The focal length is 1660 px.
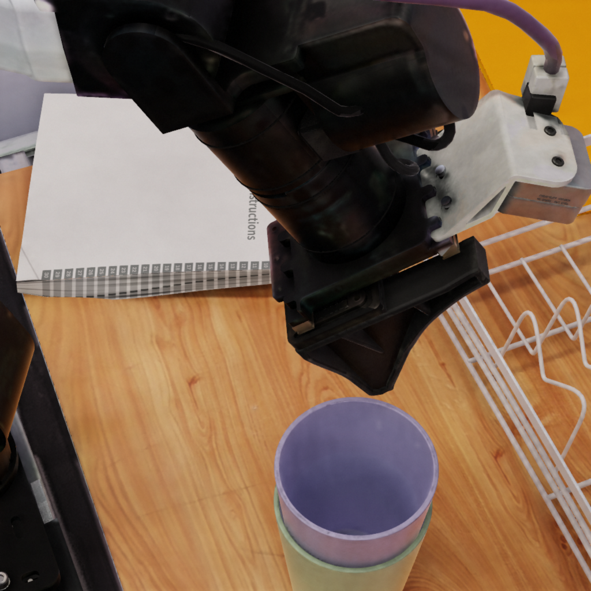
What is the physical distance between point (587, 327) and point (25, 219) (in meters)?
0.401

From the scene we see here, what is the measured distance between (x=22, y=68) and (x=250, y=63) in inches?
3.94

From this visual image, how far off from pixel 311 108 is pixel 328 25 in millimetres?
42

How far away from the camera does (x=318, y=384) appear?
111.0 centimetres

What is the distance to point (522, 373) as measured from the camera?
3.665ft

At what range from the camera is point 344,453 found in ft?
3.097

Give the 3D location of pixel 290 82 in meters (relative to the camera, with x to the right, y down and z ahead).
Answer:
(-0.002, -0.085, 0.664)

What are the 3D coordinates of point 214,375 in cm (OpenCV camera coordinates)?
(-5.4, 5.4, 111.4)

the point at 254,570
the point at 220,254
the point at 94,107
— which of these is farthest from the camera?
the point at 94,107

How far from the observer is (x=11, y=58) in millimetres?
684

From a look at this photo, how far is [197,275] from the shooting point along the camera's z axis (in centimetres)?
114.1

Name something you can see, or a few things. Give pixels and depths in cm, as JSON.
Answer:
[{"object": "white dish rack", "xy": [546, 438], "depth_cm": 95.3}]

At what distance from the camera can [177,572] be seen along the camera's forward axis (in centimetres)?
102.9

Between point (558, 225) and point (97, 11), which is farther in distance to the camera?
point (558, 225)

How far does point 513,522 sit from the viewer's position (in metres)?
1.051

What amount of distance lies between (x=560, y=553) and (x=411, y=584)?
0.097 meters

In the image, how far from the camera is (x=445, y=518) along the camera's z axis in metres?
1.052

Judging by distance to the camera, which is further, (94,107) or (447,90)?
(94,107)
